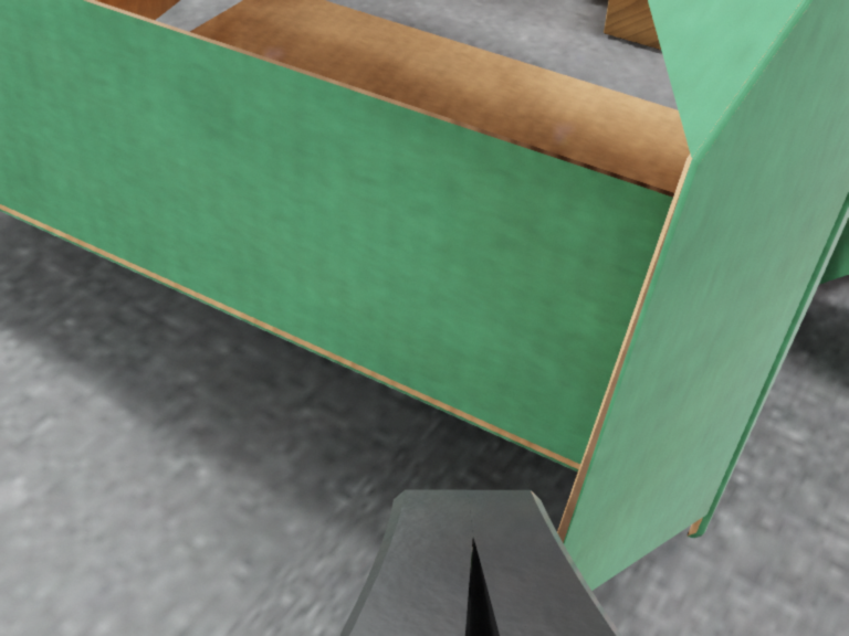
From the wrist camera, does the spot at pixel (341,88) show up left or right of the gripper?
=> Left.
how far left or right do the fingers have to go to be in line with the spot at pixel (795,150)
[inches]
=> 1.4 inches right.
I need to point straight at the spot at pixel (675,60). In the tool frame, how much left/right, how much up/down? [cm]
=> 2.0 centimeters right, 4.7 centimeters up.
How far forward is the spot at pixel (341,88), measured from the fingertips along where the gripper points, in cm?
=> 8.2 centimeters.
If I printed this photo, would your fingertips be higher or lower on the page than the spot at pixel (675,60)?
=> Lower.
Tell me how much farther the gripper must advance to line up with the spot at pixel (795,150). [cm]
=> 2.8 centimeters.
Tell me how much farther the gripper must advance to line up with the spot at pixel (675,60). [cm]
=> 1.8 centimeters.
